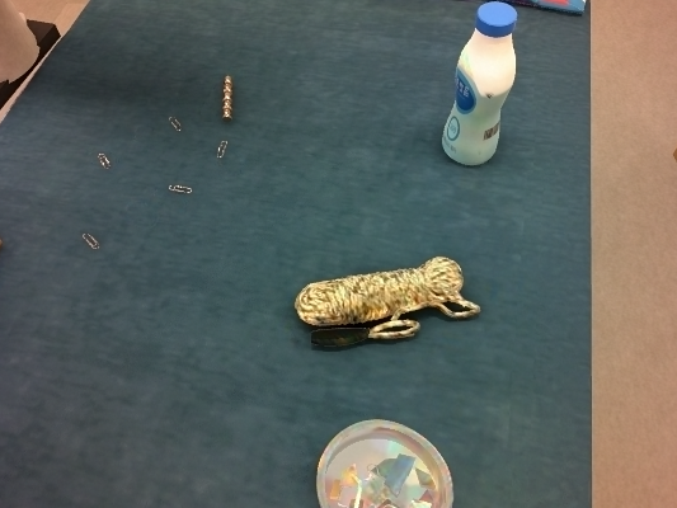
- camera range to the white bottle seen at <488, 56>: 0.629m
- point <153, 490> depth value: 0.548m
- point <667, 423> range from camera: 1.307m
- depth of point <631, 413>: 1.322m
- 3D dist the white bottle seen at <488, 56> to point <106, 154>: 0.468m
- closer to camera (point <529, 417> vs point <330, 189>): point <529, 417>
